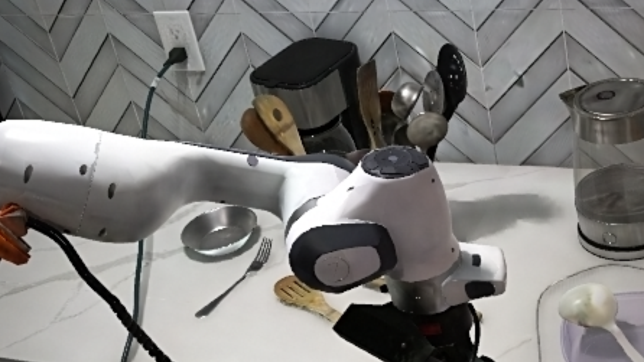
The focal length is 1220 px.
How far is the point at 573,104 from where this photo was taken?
175.3 cm

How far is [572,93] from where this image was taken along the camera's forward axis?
1.792 meters

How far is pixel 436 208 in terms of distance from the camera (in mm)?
1254

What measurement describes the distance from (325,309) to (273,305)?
0.099m

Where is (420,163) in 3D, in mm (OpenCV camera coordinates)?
(101, -18, 1246)

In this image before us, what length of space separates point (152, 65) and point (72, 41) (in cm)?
17.9

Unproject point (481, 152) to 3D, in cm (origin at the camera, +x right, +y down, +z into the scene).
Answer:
(27.7, -5.0, 211.5)

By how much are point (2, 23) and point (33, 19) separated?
0.086 meters

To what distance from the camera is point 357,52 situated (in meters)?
2.046

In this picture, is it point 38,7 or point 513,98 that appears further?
point 38,7

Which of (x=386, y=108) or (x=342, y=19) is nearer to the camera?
(x=386, y=108)

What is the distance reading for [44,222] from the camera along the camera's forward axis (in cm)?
118.7

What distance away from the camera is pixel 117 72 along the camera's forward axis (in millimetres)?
2390

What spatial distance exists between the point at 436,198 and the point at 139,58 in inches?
47.87

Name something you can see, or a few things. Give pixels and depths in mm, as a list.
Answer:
- metal serving spoon (422,129): 1812 mm
- metal ladle (406,98): 1811 mm
- black slotted spoon (446,64): 1793 mm
- glass electric kettle (634,157): 1718 mm
- wooden spatula (363,75): 1788 mm

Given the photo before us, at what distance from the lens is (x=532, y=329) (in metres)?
1.710

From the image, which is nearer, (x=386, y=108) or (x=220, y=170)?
(x=220, y=170)

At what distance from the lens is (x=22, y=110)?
2571 mm
